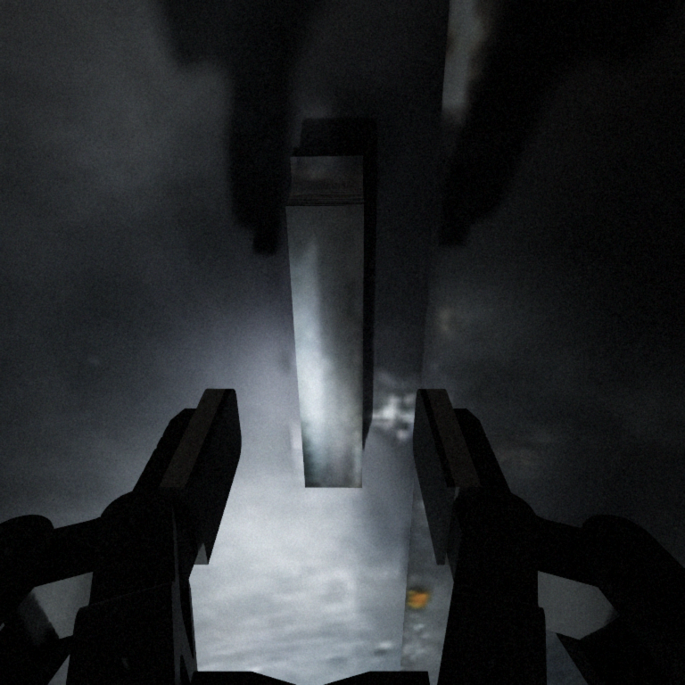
Query: Must the end effector translate rightward to align with the spot at pixel column 561, row 450? True or false?
Result: True.
Query: how far should the hand go to the side and up or down to be in front of the spot at pixel column 650, row 204
Result: Right: 9.4 centimetres, then up: 4.8 centimetres.
Query: I'm aiming for the spot at pixel column 268, row 176: left or right from here?
Result: Left.
Query: How far ahead along the tool axis is the spot at pixel column 561, row 450 from the TCP?
Result: Around 4.4 centimetres.
Query: Based on the wrist camera, what up or down move of the end effector aligns it with the spot at pixel column 561, row 450?
Result: Down: 4.6 centimetres.
